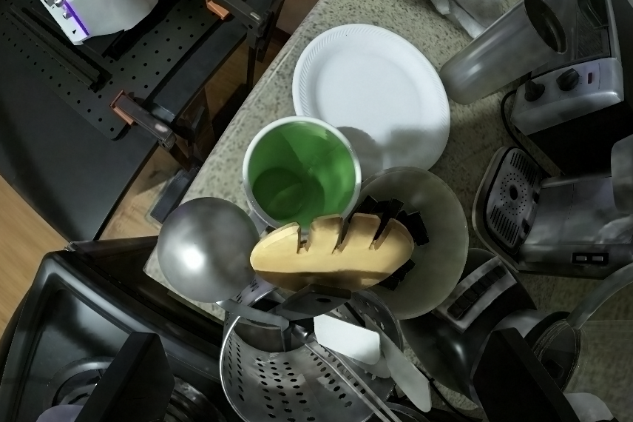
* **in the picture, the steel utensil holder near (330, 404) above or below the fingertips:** Below.
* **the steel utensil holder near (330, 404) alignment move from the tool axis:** 1 centimetre right, 16 centimetres down.
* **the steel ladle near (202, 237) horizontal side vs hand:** Left.
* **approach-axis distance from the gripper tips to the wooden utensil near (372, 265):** 5 centimetres.
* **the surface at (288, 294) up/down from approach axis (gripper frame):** The gripper should go 15 centimetres down.
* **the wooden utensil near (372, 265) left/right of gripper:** Right.
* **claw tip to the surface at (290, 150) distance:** 23 centimetres.
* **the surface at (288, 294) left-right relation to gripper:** Left.
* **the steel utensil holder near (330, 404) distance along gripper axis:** 9 centimetres.
